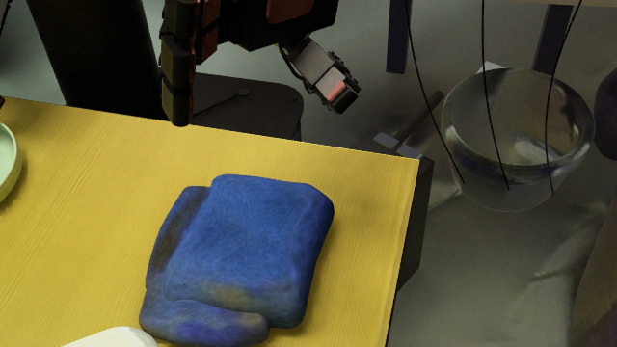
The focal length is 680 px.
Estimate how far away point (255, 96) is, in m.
1.52
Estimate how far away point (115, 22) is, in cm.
102.1
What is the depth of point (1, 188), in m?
0.85
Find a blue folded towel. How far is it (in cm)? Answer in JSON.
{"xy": [202, 292], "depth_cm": 70.9}
